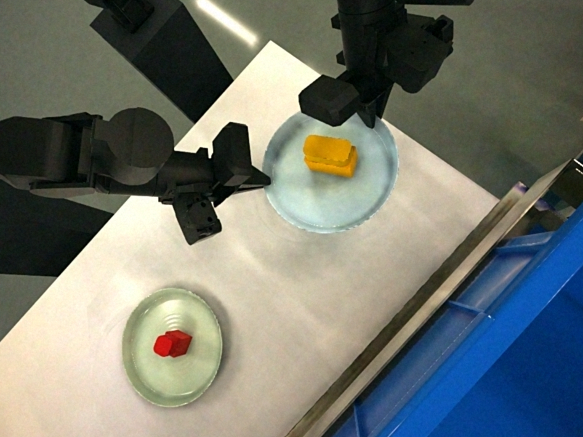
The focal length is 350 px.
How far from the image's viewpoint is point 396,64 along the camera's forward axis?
1.167ft

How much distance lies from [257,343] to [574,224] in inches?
17.43

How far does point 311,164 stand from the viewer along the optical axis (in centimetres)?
46.6

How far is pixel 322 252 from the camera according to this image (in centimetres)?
55.7

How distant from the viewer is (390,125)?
57.5 centimetres

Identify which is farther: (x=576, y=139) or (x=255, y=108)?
(x=576, y=139)

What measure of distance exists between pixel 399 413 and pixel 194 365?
419mm

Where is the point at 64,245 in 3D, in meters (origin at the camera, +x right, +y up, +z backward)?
(-0.523, -0.063, -0.800)

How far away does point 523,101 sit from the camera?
1267 millimetres

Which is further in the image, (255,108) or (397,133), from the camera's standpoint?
(255,108)

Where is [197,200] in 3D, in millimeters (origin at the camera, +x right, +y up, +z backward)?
(-108, 20, -403)

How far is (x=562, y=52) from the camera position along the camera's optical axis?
127.2 cm

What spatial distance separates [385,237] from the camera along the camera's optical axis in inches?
21.24

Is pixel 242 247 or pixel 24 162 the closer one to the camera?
pixel 24 162

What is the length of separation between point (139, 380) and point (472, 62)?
1470mm

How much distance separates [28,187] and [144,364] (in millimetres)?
357

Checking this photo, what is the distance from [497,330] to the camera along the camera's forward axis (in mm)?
220
